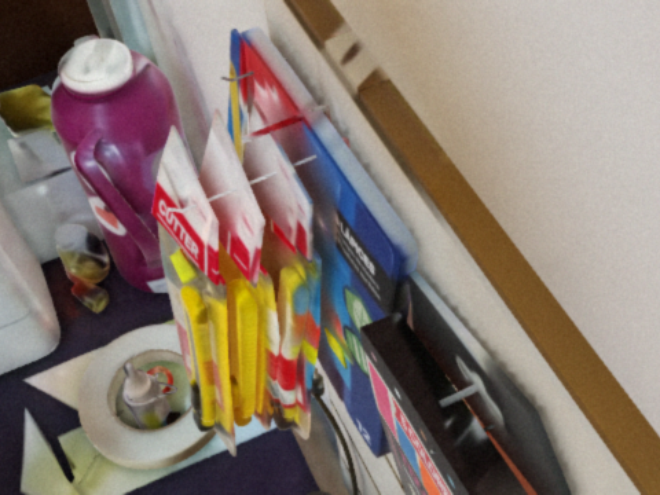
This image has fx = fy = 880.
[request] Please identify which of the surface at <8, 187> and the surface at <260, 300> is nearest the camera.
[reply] The surface at <260, 300>
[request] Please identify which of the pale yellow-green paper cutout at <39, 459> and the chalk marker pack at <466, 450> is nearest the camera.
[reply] The chalk marker pack
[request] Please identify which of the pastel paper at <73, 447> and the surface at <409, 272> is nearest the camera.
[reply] The surface at <409, 272>
